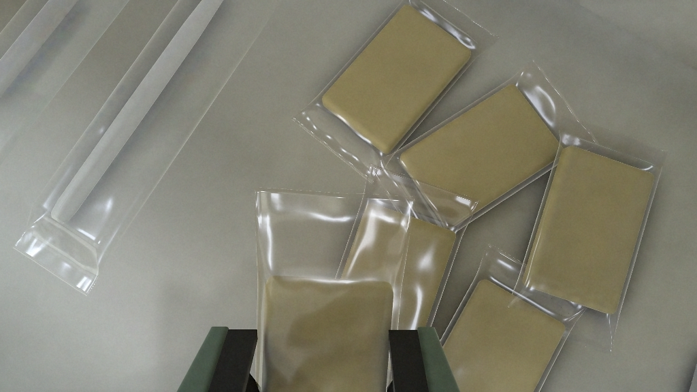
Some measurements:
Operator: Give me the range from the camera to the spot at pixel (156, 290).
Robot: 23.1 cm
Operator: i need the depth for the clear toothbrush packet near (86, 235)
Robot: 22.4 cm
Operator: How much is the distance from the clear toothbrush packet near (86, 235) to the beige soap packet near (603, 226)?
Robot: 18.5 cm
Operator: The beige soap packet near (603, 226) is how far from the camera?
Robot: 21.6 cm
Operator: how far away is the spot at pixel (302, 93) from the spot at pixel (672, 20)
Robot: 14.1 cm
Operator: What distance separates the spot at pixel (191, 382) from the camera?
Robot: 13.8 cm
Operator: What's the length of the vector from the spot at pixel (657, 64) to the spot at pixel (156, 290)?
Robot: 21.3 cm
